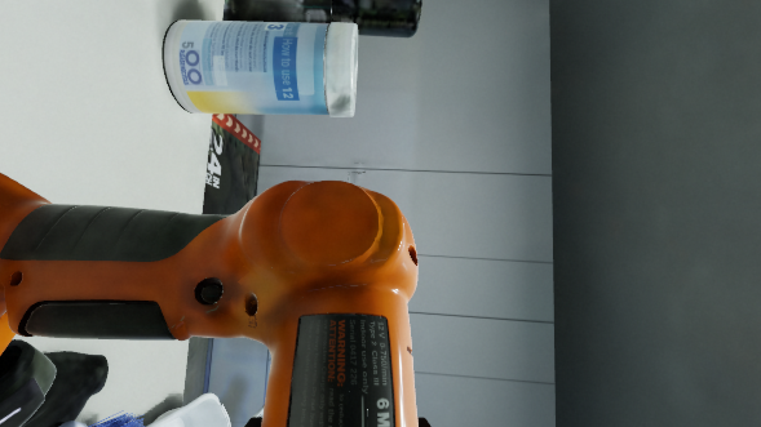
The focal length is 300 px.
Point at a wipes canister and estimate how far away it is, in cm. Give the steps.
Pixel: (270, 80)
Endpoints: (162, 66), (325, 68)
Size in pixels = √((325 - 162)² + (68 - 66)²) = 163 px
Physical size ≈ 18.0 cm
Distance from the camera = focal length × physical size / size in pixels = 300 × 18.0 / 163 = 33.1 cm
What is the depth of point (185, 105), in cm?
36.8
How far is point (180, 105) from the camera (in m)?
0.371
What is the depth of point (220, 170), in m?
1.240
